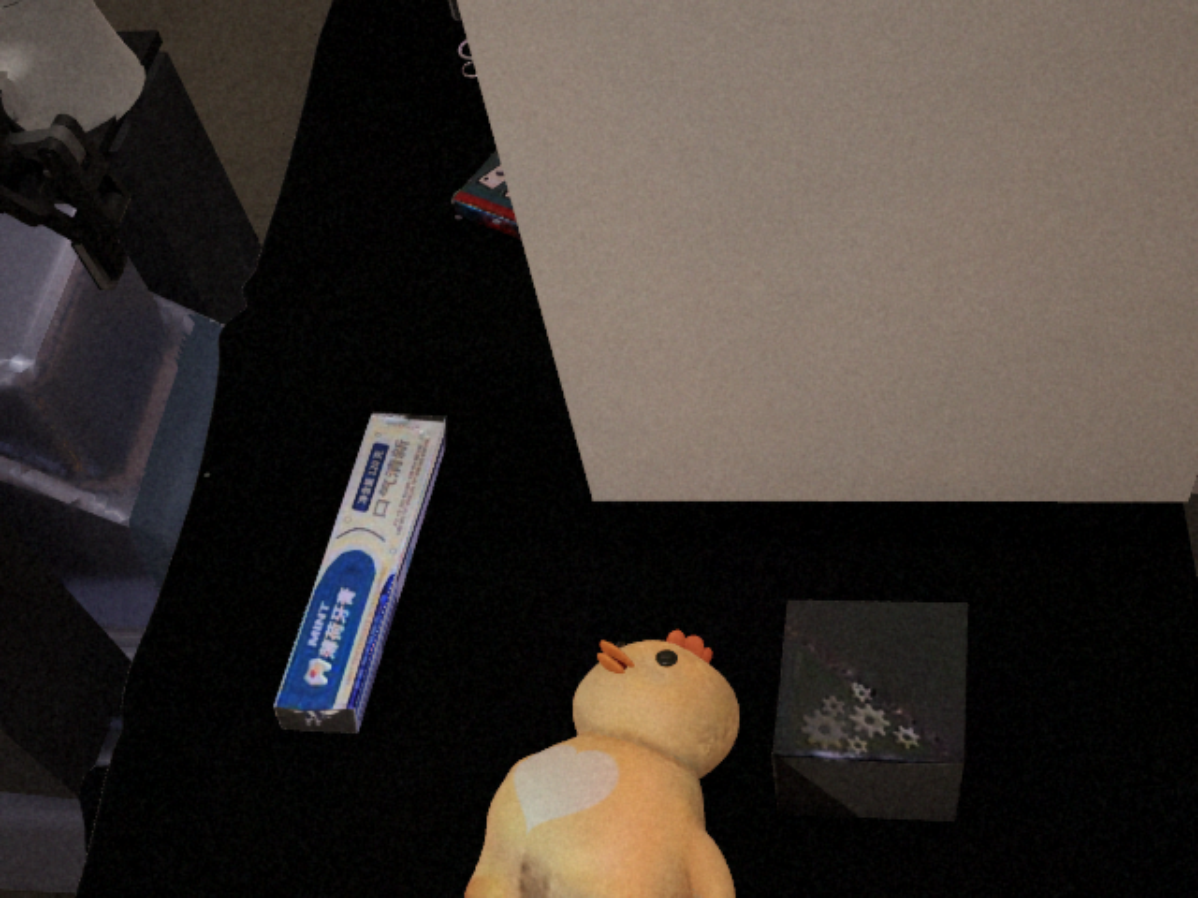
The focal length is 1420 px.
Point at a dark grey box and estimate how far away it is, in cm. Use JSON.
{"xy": [861, 713], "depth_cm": 79.8}
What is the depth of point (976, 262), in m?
0.722
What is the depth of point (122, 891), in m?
0.895
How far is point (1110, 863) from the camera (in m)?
0.817
